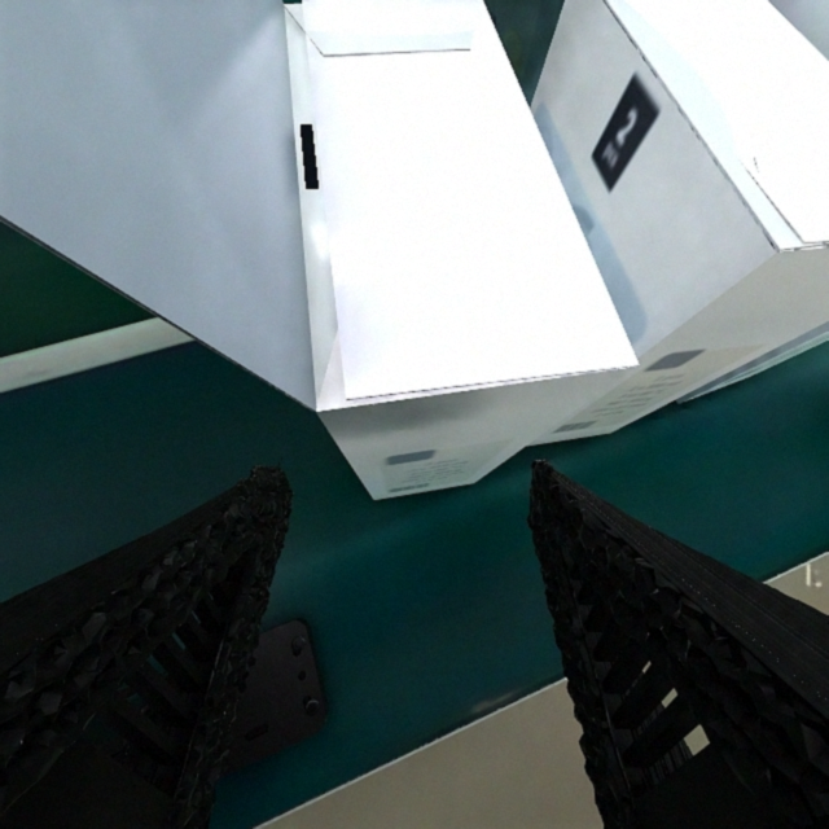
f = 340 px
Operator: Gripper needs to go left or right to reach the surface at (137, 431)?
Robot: left
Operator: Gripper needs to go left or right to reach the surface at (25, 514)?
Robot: left
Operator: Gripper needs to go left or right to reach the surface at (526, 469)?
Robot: right
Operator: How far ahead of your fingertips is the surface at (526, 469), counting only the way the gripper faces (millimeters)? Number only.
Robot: 157
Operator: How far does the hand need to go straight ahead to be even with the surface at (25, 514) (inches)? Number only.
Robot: 4.5
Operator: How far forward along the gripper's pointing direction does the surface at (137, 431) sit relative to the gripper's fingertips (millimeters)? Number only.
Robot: 171
